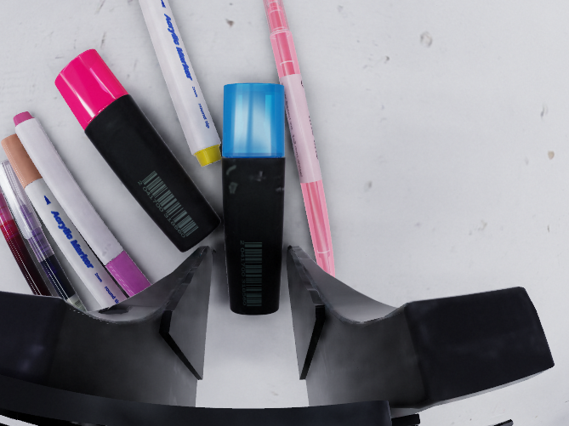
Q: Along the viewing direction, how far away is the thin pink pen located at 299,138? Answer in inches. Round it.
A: approximately 6 inches
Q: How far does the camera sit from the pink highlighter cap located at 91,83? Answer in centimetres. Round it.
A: approximately 13 centimetres
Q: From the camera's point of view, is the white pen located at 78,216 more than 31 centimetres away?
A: no
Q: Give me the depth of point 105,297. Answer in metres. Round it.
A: approximately 0.15 metres
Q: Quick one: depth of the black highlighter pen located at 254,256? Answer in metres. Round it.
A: approximately 0.15 metres
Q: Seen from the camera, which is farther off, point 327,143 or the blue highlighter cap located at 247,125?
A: point 327,143
